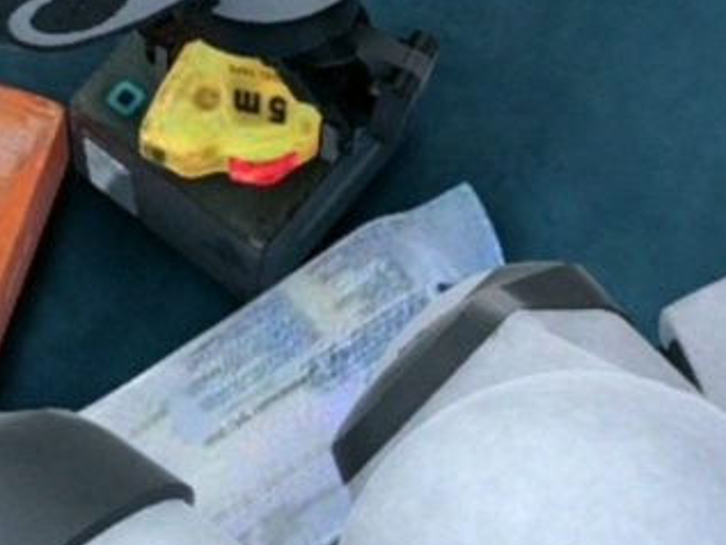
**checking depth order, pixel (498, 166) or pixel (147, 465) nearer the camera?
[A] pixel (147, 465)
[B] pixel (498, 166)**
A

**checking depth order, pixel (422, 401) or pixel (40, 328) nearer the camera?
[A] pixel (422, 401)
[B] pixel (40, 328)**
A

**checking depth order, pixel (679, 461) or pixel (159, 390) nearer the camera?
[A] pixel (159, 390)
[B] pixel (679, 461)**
B

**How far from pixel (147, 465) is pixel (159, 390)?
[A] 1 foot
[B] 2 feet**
B

